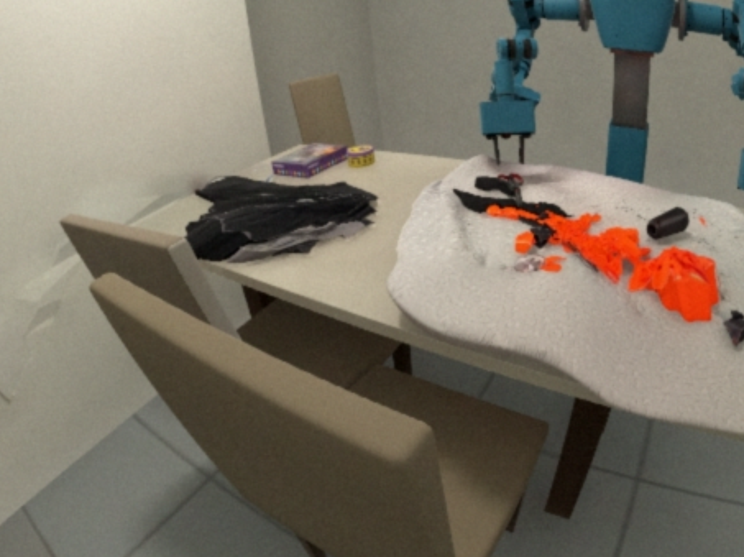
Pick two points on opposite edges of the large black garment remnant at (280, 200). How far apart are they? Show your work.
Physical size ≈ 48.8 cm
Edges: (185, 228), (344, 182)
Apparent size = √((344 - 185)² + (228 - 182)²) = 166 px
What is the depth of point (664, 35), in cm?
118.9
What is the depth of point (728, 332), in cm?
64.3
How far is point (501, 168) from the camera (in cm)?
138.7
